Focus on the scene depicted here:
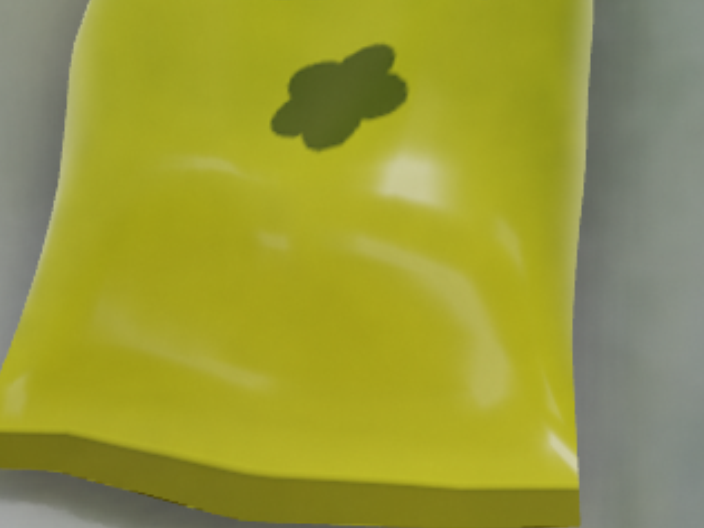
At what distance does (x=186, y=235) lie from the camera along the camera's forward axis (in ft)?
0.340

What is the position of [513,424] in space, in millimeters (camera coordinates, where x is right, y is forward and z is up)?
(10, 102, -9)

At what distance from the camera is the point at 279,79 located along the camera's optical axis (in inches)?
4.22

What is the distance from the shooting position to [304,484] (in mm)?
102

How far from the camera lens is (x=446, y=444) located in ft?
0.336

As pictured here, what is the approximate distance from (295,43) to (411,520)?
31mm

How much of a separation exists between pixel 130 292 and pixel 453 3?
0.090 feet

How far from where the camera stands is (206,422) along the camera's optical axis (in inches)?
4.08

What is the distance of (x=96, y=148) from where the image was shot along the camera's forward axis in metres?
0.108

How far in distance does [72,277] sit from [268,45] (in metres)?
0.019

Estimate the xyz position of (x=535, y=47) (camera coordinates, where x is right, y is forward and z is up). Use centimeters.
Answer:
(1.2, 11.0, 1.4)

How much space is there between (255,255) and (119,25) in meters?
0.021

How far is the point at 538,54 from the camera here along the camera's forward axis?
0.360 feet

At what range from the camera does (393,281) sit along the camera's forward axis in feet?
0.334
